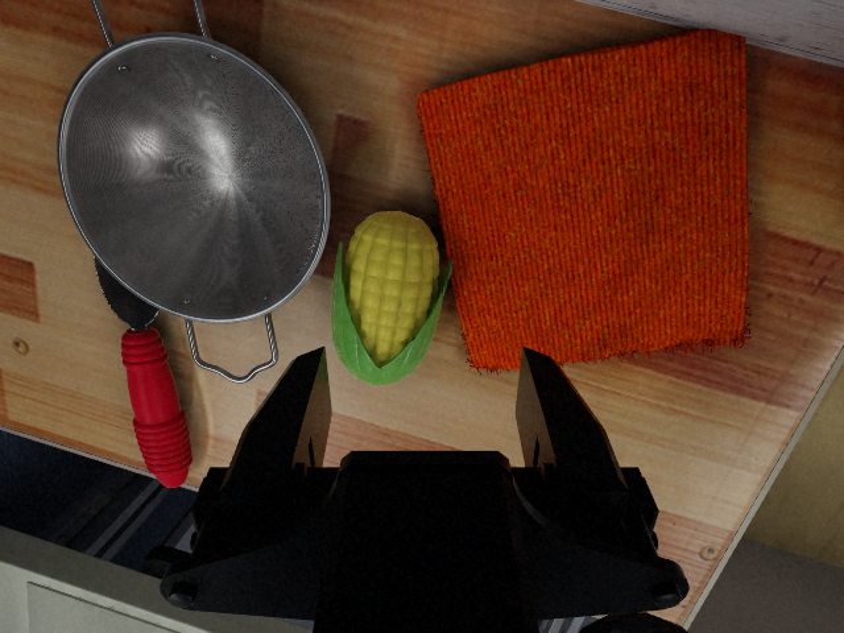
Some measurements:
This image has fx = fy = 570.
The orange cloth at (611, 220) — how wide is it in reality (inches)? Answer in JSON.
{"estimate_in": 4.1}
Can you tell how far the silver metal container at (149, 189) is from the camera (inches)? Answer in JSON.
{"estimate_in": 8.8}
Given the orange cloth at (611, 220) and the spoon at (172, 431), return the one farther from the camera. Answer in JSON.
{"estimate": "spoon"}
